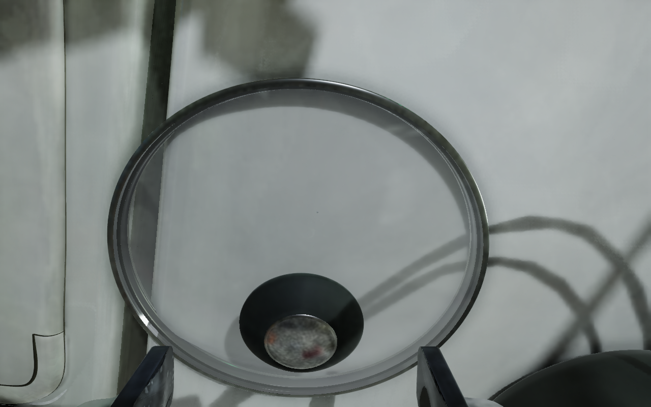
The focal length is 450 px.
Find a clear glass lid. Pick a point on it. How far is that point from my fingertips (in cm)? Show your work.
Where the fingertips would meet: pixel (300, 352), depth ≈ 17.3 cm
Clear glass lid: pixel (321, 179), depth ≈ 19.1 cm
Ahead = object depth - fingertip depth = 19.1 - 17.3 = 1.8 cm
Right of the fingertips ≈ 0.8 cm
Down from the fingertips ≈ -6.7 cm
Total distance = √(ahead² + right² + down²) = √(1.8² + 0.8² + (-6.7)²) = 7.0 cm
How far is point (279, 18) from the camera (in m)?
0.185
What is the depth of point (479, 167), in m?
0.216
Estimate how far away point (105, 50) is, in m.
0.186
